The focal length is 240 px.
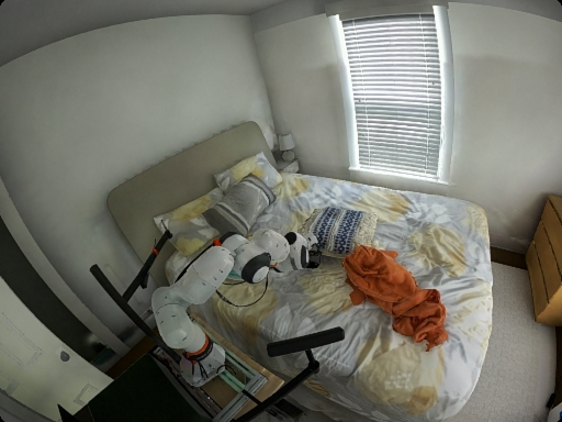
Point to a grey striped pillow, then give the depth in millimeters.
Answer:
(225, 214), 1661 millimeters

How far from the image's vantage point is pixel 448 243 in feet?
3.950

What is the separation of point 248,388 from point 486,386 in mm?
1581

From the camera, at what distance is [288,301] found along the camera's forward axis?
3.831 feet

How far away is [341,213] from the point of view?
1.537 m

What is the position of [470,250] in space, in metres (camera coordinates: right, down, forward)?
(1.131, 0.233, 1.107)

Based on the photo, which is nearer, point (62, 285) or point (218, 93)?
point (62, 285)

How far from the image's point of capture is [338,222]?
57.61 inches

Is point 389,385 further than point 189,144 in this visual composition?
No

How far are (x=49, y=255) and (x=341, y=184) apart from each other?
2.448m

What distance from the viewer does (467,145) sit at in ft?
5.278

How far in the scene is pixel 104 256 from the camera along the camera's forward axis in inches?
58.26

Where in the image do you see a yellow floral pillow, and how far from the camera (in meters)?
(256, 165), 2.136 meters

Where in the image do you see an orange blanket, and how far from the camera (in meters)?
[375, 273], 1.092 meters

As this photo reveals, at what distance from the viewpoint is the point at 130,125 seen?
1477 millimetres

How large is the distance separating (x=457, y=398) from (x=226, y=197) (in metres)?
1.845

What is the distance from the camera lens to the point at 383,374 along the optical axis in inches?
28.93

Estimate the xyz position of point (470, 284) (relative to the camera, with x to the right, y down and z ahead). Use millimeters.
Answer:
(982, 379, 932)

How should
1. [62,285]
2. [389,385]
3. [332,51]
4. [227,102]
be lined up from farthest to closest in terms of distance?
[227,102]
[332,51]
[62,285]
[389,385]

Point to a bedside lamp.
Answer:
(284, 141)

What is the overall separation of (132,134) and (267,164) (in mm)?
1234
